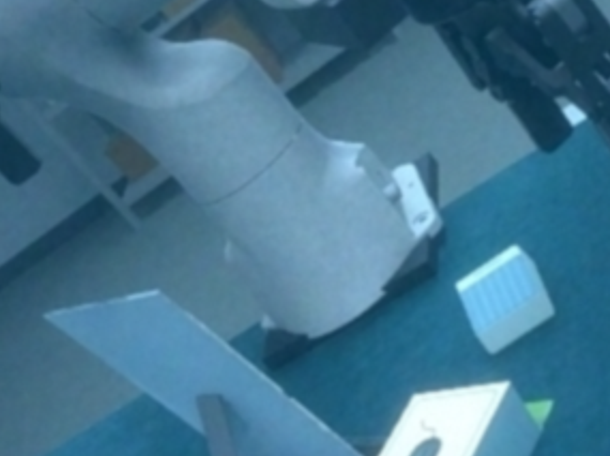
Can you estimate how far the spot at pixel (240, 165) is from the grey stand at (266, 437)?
22.2 centimeters.
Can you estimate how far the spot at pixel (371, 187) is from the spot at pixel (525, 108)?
34.8 centimeters.
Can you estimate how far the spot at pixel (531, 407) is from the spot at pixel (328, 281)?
27.2 centimeters.
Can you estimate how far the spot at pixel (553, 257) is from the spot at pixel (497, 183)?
17.1 centimeters.
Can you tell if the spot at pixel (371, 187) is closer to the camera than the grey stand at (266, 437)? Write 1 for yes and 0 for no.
0
